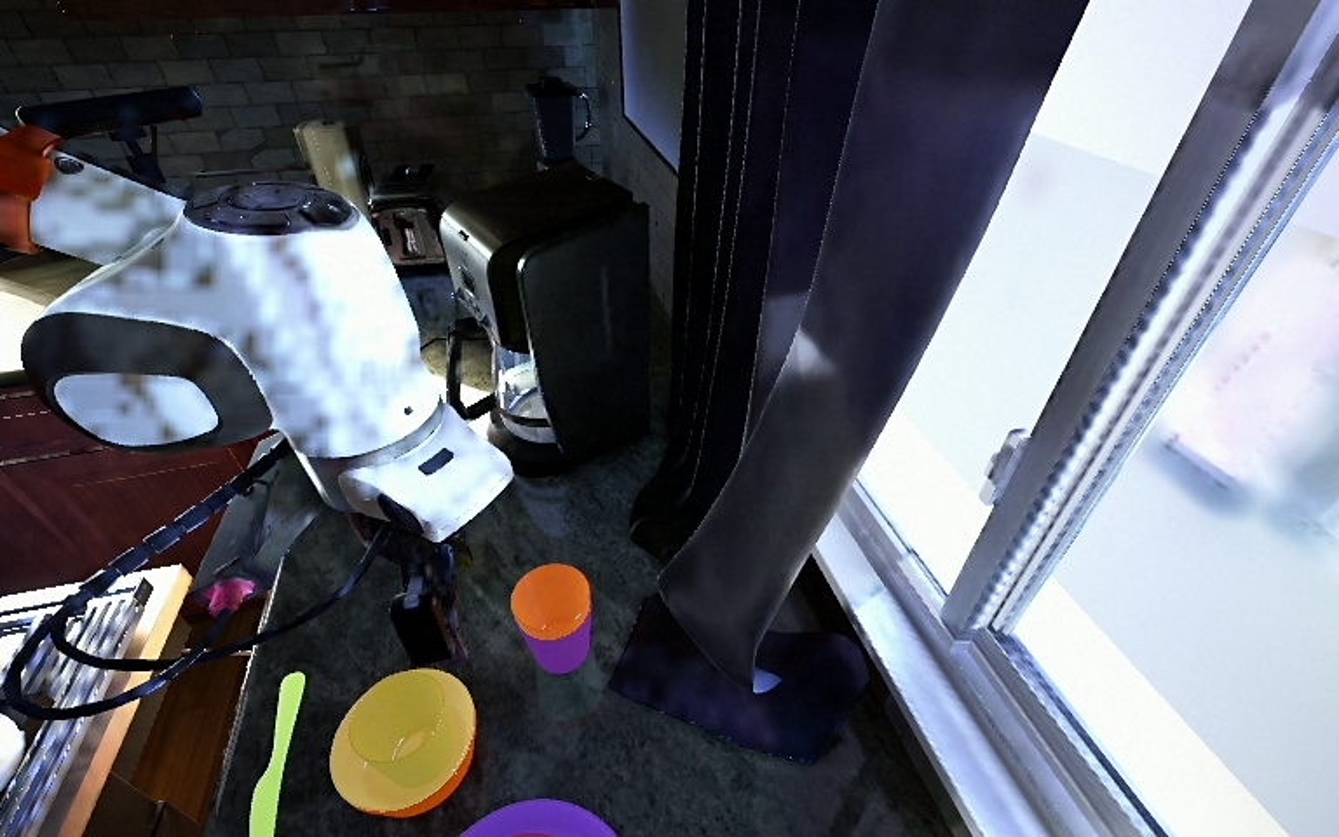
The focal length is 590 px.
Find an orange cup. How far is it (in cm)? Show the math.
Pixel: (562, 590)
Opposite edges: (511, 601), (588, 601)
Size in the image = 588 - 511 = 77 px
True size ≈ 7.8 cm
Distance = focal length * true size / size in the image = 590 * 7.8 / 77 = 59.8 cm
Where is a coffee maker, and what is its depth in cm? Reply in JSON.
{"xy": [581, 231], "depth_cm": 67.5}
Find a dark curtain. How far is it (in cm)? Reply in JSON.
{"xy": [792, 374], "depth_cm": 42.7}
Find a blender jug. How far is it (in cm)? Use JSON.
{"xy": [548, 131], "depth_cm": 148.2}
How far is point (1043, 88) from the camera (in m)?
0.254
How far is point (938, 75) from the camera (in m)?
0.276
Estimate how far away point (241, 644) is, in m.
0.309
